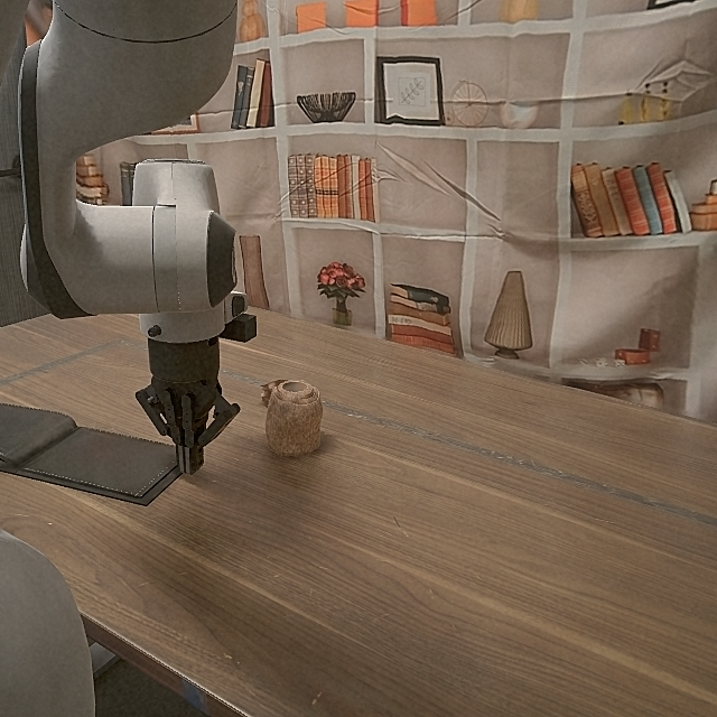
Is the gap between the camera and the point at <374, 152> smaller than 2.6 meters?
Answer:
yes
Is the gap between the camera and the brown wrap roll at <301, 419> smaller than 1.7 meters?
Answer:
yes
Is the gap between the camera and the point at <43, 404> smaller than 0.6 meters?
Answer:
no
Is the gap between the camera and the point at <138, 388> smaller than 3 meters?
Answer:
yes
Is the gap between the camera and the dark folding folio at <76, 459> smaller than 1 meter?
Answer:
yes
Is the gap between the camera and the point at <687, 328> smaller than 2 meters?
Answer:
yes
Between the point at <43, 404> and the brown wrap roll at <301, 419>, how far is it?
Answer:
0.395 meters
What depth does the camera see the point at <338, 525> at?
Answer:
0.761 meters
